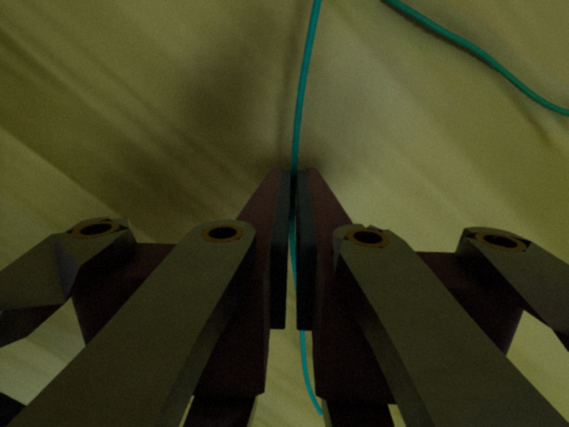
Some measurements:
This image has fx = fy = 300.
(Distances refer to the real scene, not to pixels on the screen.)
(1) Say how far the spot at pixel <195, 186> is from the spot at pixel <177, 279>.
Solution: 12.4cm
(2) Tell me the distance from the viewpoint to the spot at pixel <470, 147>.
Solution: 13.6cm
(3) Give me the range from the camera to the spot at pixel <440, 165>.
Solution: 14.0cm
(4) Check whether the distance from the camera to the spot at pixel <195, 186> exceeds 25cm.
Solution: no
